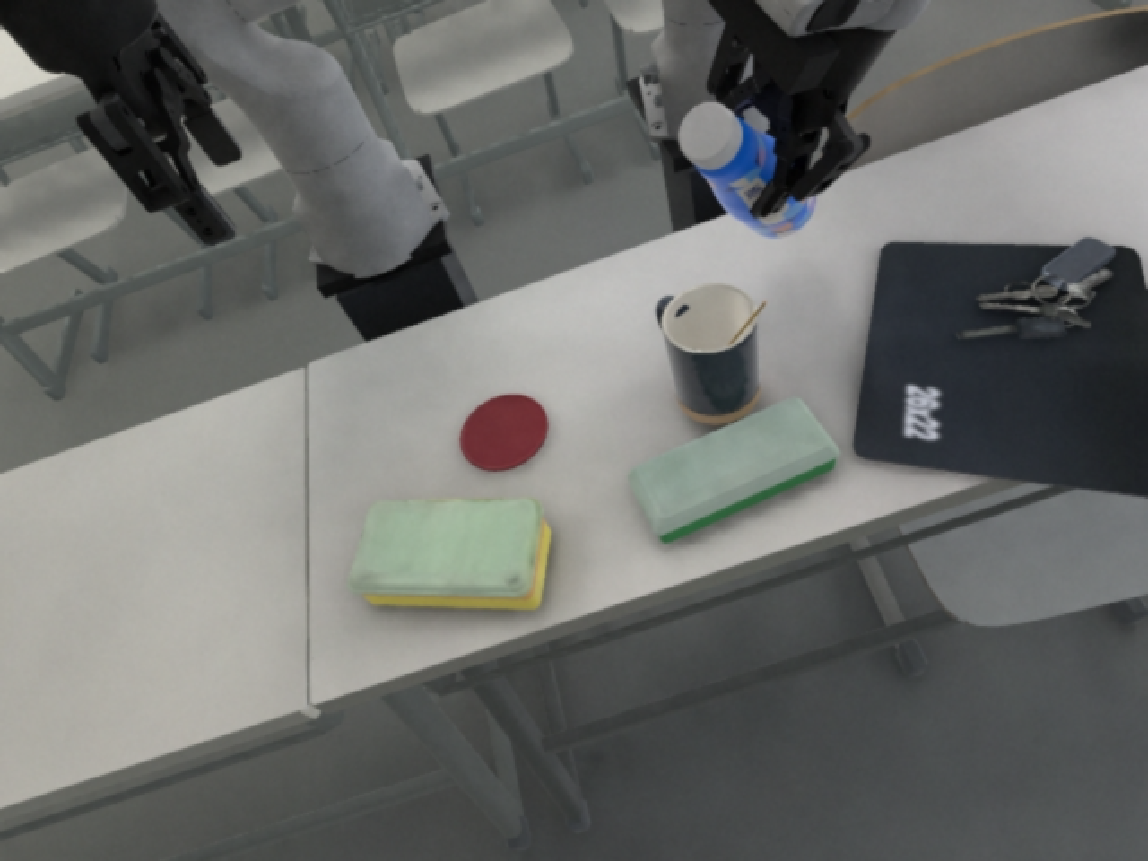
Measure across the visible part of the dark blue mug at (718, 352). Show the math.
Real size ≈ 7.5 cm
Edge pixels: (669, 364), (758, 343)
Size in pixels = √((758 − 669)² + (364 − 343)²) = 91 px
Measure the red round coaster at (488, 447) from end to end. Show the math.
Real size ≈ 8.9 cm
Edge pixels: (462, 453), (545, 412)
Size in pixels = √((545 − 462)² + (453 − 412)²) = 93 px
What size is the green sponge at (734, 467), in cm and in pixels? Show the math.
Real size ≈ 16.1 cm
Edge pixels: (642, 508), (823, 428)
Size in pixels = √((823 − 642)² + (508 − 428)²) = 198 px
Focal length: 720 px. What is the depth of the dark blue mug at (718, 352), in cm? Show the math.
Depth = focal length × real size ÷ size in pixels = 720 × 7.5 ÷ 91 = 59.3 cm
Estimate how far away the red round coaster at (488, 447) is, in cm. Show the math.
Depth = focal length × real size ÷ size in pixels = 720 × 8.9 ÷ 93 = 68.9 cm
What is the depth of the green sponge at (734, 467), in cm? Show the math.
Depth = focal length × real size ÷ size in pixels = 720 × 16.1 ÷ 198 = 58.5 cm
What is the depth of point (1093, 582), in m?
0.84
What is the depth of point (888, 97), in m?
0.80
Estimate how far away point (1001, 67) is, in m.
0.80
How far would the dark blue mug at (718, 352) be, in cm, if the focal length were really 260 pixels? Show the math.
Depth = focal length × real size ÷ size in pixels = 260 × 7.5 ÷ 91 = 21.4 cm
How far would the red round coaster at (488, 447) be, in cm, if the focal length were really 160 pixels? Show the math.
Depth = focal length × real size ÷ size in pixels = 160 × 8.9 ÷ 93 = 15.3 cm
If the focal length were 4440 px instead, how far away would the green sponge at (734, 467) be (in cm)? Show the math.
Depth = focal length × real size ÷ size in pixels = 4440 × 16.1 ÷ 198 = 361.0 cm
